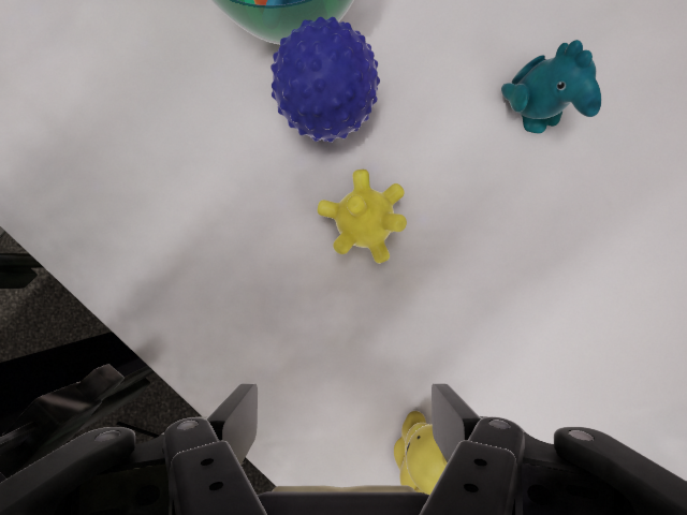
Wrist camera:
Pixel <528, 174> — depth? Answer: 29.9 cm
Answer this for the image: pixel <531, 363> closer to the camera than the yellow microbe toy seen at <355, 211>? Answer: no
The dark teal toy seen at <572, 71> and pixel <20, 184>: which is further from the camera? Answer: pixel <20, 184>
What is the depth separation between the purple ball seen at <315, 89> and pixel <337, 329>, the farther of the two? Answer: 7.1 cm
